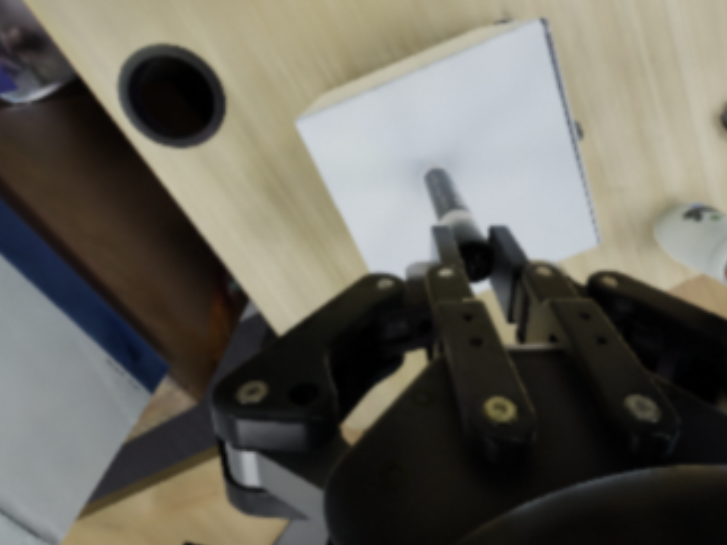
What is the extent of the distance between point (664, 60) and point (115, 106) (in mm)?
531

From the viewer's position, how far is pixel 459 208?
7.40 inches

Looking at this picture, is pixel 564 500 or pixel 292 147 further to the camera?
pixel 292 147

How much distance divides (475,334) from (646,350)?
6.3cm

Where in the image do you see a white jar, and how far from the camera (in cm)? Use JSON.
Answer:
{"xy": [703, 251], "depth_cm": 38.7}

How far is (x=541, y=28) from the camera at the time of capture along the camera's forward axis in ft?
0.739

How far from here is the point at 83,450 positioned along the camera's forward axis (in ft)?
1.833

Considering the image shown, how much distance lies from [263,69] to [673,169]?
1.448 feet

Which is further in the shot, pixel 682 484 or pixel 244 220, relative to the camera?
pixel 244 220

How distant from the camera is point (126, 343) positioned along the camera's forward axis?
669 mm

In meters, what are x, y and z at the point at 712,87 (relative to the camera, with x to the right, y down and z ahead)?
(0.362, -0.190, 0.380)

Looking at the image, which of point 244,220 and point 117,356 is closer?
point 244,220

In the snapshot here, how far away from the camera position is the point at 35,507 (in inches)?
19.61

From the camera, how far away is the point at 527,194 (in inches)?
10.87

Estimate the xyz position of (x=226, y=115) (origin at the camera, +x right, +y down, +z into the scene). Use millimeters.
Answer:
(-126, -153, 414)

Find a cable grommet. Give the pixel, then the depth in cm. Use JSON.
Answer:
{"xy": [142, 119], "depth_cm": 42.1}

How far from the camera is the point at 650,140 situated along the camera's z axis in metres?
0.409

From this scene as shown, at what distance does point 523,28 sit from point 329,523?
0.842 ft

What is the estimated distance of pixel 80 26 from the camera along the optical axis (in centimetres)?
38.2
